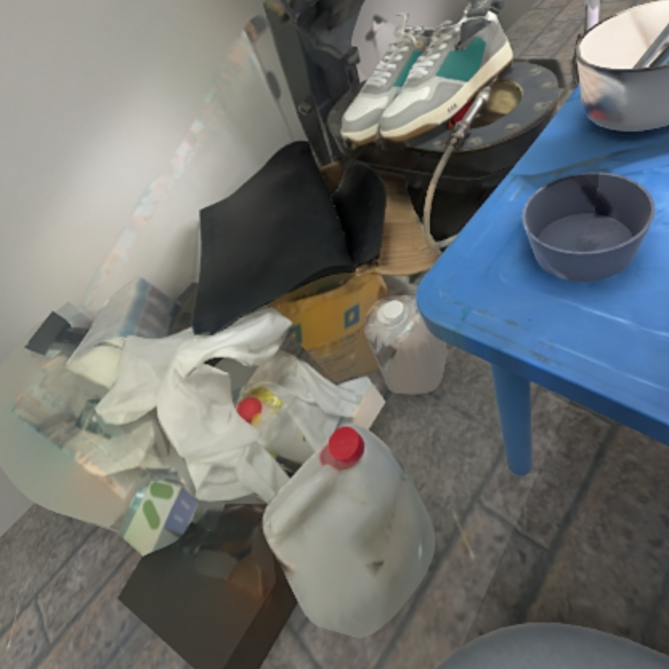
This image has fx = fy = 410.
Distance from camera to the spot at pixel column 589, row 518: does it exceed 1 meter? Write 1 for yes and 0 for no. 0
please estimate depth for the small dark grey container at column 568, row 238
Tell me briefly. Somewhere near 0.292 meters.
Please give distance of the white plastic bag at column 162, row 374 from the small dark grey container at column 568, row 238. Tell me briefly. ~0.555 meters
Which is farther out, the spot at pixel column 379, row 589 or the clear plastic bottle at column 392, row 344? Tell me briefly. I'd go with the clear plastic bottle at column 392, row 344.
What's the camera depth reading for the white plastic jug at column 363, row 523? Tell me briefly. Maybe 0.501 meters.
What's the depth of the white plastic bag at column 162, row 374 in this frame? Tell me briefly. 0.625 meters or so.
